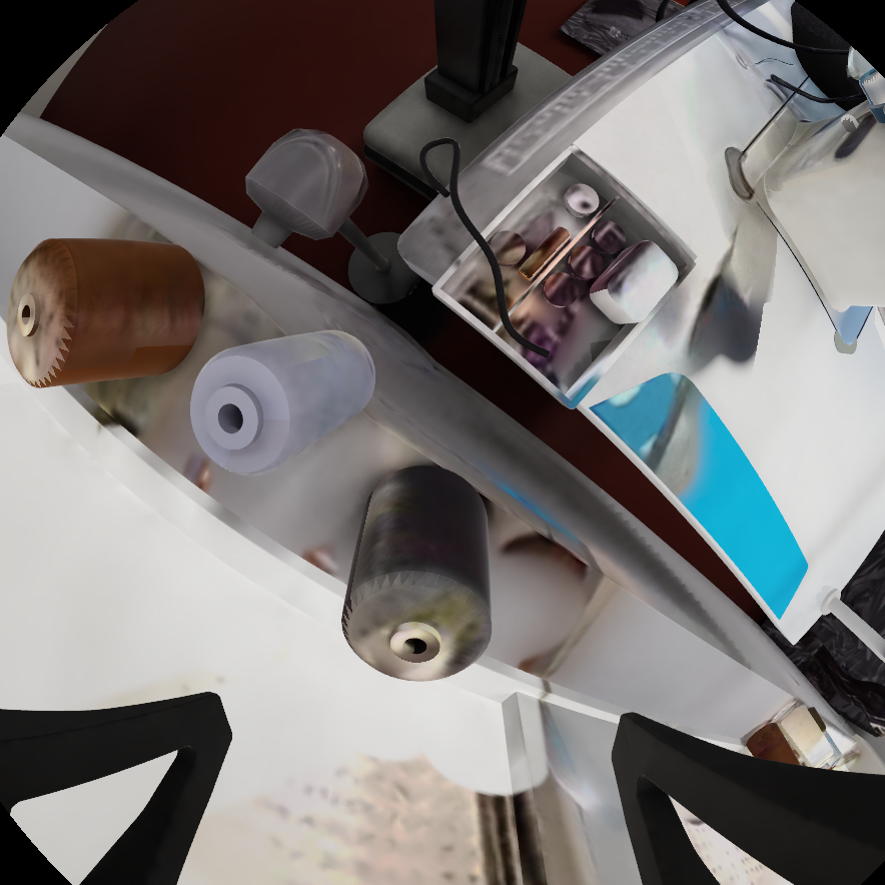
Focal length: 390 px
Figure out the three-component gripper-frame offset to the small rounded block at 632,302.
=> 102 mm to the right / 140 mm up / 131 mm forward
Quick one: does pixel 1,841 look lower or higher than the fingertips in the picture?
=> Lower
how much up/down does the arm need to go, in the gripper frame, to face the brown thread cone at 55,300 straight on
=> 126 mm up
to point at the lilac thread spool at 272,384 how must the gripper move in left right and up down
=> 43 mm to the left / 80 mm up
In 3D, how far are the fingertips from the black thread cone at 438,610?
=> Approximately 69 mm
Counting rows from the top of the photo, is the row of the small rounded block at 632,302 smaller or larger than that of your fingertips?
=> Smaller
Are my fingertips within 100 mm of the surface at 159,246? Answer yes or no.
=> No
